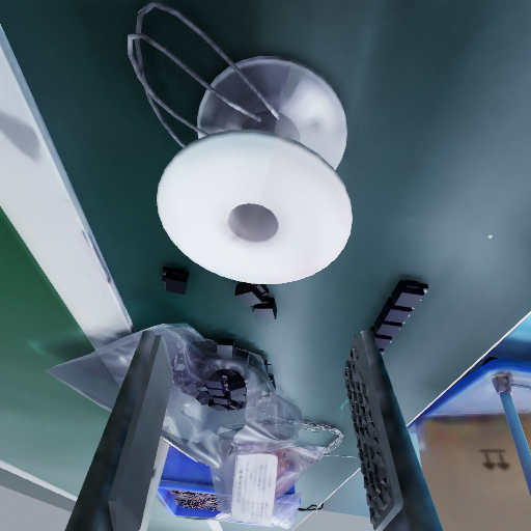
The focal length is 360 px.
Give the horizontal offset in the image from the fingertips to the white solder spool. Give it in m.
right: 0.002 m
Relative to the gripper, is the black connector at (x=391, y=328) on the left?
no
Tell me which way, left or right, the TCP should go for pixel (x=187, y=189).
left
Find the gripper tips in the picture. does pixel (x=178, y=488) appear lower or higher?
lower
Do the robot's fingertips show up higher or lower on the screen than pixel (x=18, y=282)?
lower
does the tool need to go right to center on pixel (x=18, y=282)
no
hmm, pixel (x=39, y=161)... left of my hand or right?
left
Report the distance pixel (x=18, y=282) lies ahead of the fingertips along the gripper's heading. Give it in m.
approximately 0.133 m
